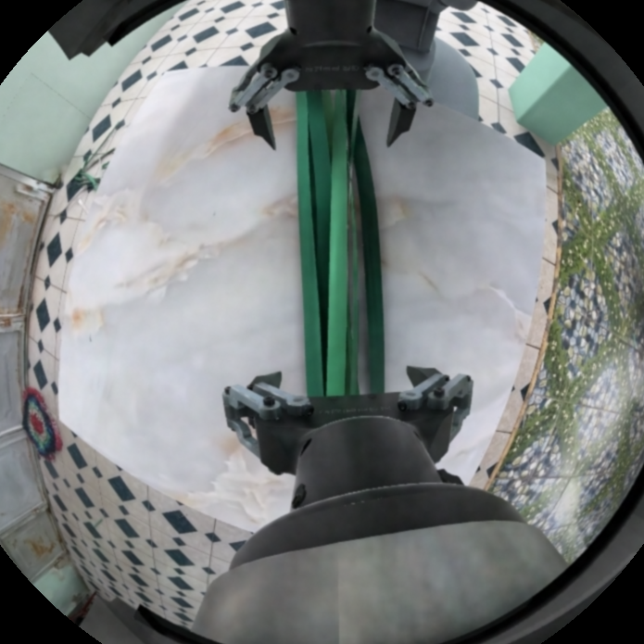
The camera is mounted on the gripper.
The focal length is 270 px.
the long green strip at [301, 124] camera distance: 9.3 inches.
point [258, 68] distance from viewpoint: 4.4 inches.
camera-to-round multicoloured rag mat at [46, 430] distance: 29.8 inches.
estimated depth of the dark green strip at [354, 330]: 8.8 inches.
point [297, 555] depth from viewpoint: 1.0 inches.
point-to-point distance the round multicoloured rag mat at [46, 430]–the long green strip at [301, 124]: 62.9 inches.
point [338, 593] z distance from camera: 0.8 inches.
